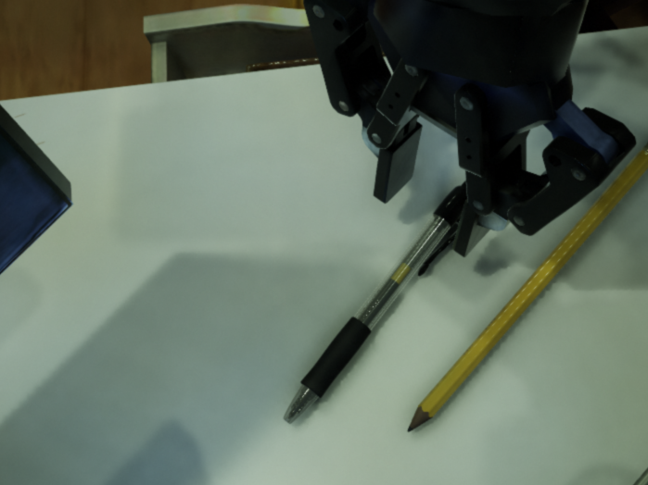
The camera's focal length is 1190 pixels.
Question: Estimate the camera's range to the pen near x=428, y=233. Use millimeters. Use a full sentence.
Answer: Along the camera's viewing axis, the pen near x=428, y=233 is 541 mm out.

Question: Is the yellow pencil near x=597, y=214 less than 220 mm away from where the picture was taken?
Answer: no

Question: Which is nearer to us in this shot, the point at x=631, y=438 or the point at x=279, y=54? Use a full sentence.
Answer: Of the point at x=631, y=438 and the point at x=279, y=54, the camera is closer to the point at x=631, y=438.

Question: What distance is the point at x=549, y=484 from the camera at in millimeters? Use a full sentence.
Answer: Seen from the camera, the point at x=549, y=484 lies at a depth of 505 mm.

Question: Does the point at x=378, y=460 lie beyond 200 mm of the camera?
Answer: yes

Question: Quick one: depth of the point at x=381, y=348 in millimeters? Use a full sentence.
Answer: The point at x=381, y=348 sits 537 mm from the camera.

